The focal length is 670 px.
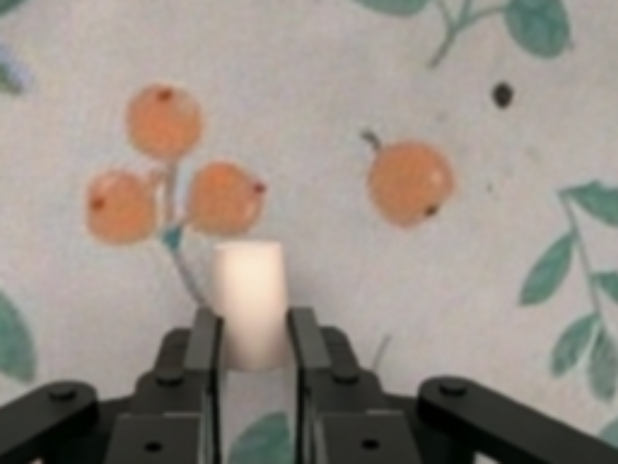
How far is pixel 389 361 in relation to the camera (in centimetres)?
20.1

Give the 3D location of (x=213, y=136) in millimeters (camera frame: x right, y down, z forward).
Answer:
(-27, -27, 187)

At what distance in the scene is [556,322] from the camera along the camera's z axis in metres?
0.203

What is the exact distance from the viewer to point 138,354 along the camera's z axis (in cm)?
19.3

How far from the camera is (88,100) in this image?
18.2 cm

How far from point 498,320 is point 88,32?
151 millimetres

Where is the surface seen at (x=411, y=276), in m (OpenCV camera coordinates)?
(0.030, 0.013, 0.195)

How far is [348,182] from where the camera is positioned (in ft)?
0.627

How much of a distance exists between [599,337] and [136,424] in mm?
169

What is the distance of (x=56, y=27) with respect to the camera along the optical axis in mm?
177

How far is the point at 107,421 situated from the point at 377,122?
11.7 cm

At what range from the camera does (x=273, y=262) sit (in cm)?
14.6

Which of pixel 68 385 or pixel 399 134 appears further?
pixel 399 134

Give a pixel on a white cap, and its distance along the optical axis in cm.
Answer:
[252, 288], 14.4 cm

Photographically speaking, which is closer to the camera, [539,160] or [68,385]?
[68,385]

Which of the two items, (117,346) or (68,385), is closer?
(68,385)

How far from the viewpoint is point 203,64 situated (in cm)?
18.4
